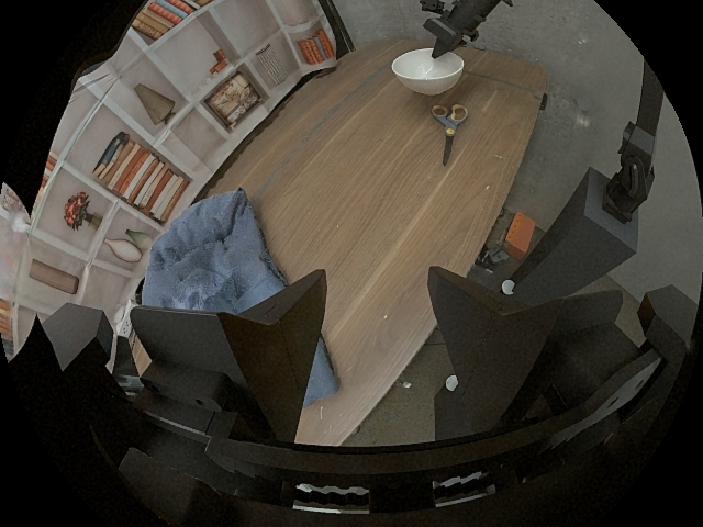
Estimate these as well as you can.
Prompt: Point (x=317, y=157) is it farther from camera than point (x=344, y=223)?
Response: yep

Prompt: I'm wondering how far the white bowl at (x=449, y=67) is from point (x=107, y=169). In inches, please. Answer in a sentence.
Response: From point (x=107, y=169) to the white bowl at (x=449, y=67) it is 31.4 in.

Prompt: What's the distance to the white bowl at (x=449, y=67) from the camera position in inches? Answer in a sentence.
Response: The depth of the white bowl at (x=449, y=67) is 14.3 in.

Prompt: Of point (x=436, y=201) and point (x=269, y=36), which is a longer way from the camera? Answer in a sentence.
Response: Of point (x=436, y=201) and point (x=269, y=36), the one farther from the camera is point (x=269, y=36).

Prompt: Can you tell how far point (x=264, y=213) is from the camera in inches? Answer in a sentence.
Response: The depth of point (x=264, y=213) is 19.8 in.

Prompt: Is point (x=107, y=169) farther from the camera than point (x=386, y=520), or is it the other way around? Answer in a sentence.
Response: Between point (x=107, y=169) and point (x=386, y=520), the greater distance from the camera belongs to point (x=107, y=169).

